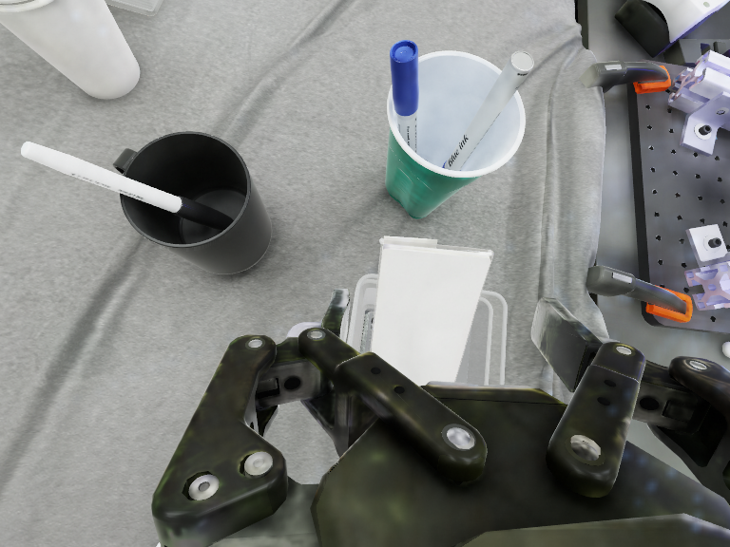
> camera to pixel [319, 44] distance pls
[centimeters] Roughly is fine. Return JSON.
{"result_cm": 38}
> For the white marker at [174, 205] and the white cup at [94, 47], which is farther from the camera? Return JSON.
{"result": "white cup"}
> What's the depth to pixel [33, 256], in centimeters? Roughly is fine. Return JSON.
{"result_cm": 31}
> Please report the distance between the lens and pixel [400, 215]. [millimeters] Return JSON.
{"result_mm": 343}
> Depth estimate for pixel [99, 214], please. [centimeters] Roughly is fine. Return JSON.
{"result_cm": 32}
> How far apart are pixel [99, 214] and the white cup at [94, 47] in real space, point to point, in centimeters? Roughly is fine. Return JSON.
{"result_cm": 14}
